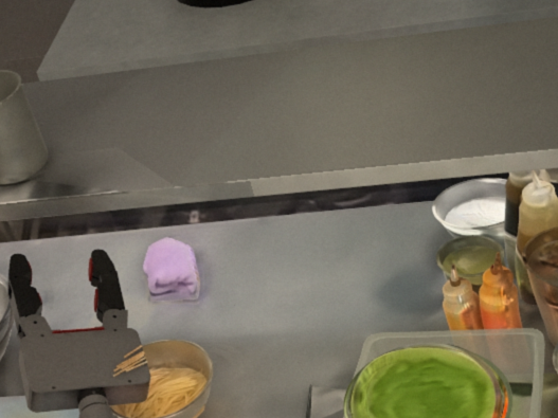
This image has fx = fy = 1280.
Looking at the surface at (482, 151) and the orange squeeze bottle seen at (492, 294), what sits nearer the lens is the surface at (482, 151).
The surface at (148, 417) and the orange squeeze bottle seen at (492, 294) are 0.54 metres apart.
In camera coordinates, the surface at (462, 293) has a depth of 1.79 metres.
